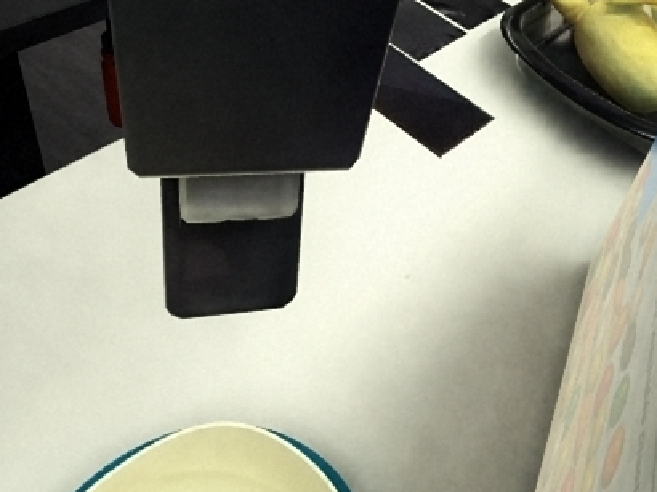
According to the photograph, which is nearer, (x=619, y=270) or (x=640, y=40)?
(x=619, y=270)

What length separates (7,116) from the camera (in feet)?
2.039

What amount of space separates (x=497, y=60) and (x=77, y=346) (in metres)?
0.271

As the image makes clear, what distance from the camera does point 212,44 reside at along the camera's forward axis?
7.3 centimetres

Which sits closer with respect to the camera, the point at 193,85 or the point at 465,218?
the point at 193,85

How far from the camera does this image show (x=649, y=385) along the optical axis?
0.156 m

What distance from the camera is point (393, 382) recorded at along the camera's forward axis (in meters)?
0.295

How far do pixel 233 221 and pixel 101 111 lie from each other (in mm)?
1395

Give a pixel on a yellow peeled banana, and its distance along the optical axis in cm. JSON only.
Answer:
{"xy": [640, 68], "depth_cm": 36.0}

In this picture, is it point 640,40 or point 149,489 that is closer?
point 149,489

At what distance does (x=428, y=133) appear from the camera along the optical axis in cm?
38.0

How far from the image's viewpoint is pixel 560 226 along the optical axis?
13.74 inches

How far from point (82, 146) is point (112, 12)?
1.385 metres

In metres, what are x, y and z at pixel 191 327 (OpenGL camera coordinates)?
(-0.048, -0.029, -0.305)

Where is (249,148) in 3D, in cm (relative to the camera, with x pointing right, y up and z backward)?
(-0.9, 1.2, -8.8)

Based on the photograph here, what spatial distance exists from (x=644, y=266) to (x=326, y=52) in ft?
0.536

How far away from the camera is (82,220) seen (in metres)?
0.331

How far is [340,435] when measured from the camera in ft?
0.926
